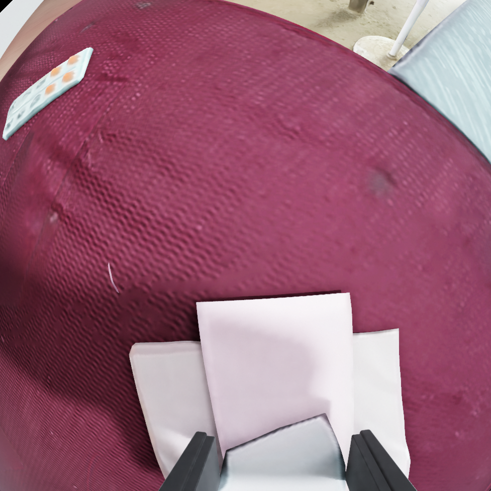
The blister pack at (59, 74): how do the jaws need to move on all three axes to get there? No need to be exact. Left 15 cm, up 21 cm, forward 2 cm
